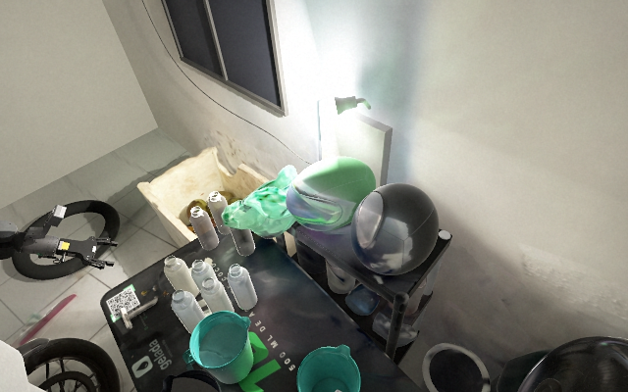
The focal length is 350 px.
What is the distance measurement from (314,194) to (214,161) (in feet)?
4.583

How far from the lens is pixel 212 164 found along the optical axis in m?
2.273

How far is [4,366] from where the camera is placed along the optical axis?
61.2cm

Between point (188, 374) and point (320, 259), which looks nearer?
point (188, 374)

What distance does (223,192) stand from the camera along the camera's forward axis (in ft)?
7.513

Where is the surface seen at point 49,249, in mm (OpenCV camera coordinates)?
(-737, 149, 970)

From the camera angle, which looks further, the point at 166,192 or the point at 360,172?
the point at 166,192

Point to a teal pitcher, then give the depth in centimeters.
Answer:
[213, 353], 95.8 centimeters

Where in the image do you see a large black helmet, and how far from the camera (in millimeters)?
[383, 217], 925 millimeters

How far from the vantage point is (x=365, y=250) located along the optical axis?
96.0 cm

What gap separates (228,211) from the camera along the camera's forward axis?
1202mm

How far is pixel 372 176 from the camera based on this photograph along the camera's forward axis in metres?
1.107

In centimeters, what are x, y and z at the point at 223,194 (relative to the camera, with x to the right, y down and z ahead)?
(-59.4, -1.0, 227.9)

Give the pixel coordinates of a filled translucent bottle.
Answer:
[215, 303]

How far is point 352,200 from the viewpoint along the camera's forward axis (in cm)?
106.6

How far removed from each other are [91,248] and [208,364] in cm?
49.2

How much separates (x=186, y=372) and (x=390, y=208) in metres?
0.662

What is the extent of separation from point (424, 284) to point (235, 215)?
0.693 metres

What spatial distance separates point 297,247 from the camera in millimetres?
1394

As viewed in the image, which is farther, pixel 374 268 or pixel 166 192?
pixel 166 192

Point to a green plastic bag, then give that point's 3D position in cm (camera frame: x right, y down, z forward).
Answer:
[267,203], at (-15.5, 2.5, 116.1)
